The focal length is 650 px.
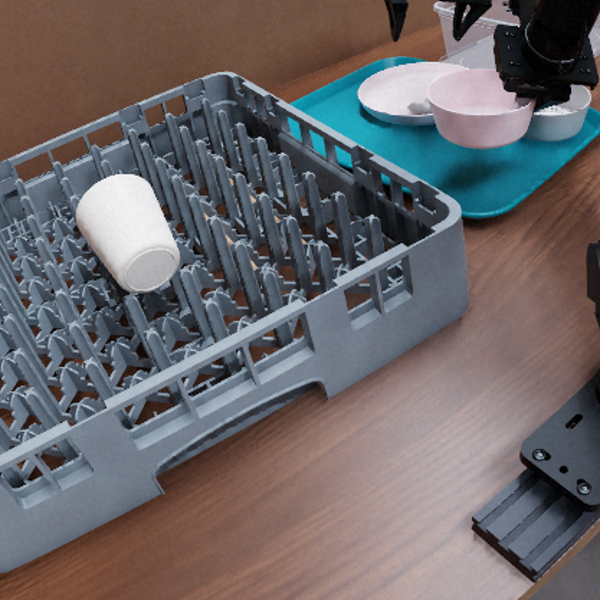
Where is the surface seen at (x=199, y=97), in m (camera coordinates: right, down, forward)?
(-0.141, -0.275, 0.851)

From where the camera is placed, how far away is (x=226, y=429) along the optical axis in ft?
1.694

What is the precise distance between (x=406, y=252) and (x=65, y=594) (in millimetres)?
371

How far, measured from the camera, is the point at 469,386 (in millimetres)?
517

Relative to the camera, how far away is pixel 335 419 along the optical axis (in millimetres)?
519

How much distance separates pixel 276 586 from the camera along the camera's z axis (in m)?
0.419

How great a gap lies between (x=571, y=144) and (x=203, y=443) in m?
0.568

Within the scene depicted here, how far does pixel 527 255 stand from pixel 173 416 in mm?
375

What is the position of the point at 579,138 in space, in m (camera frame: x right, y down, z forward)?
(0.355, -0.198, 0.752)

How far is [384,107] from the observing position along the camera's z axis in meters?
0.891

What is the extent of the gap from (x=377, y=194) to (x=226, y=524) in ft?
1.130

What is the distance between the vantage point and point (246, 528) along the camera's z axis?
1.500 feet

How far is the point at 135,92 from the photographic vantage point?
2.931 ft

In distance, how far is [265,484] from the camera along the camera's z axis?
1.588ft
